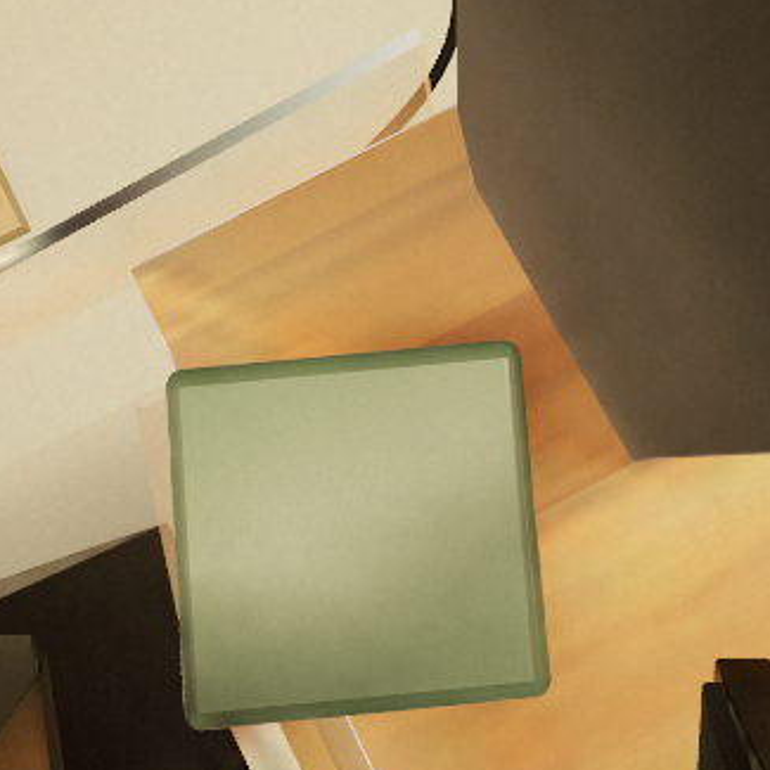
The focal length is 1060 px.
What's the minimum gripper opening that fits around the green block? Answer in millimeters.
29mm

What distance is the green block from the camera at? Answer in millimeters.
85mm

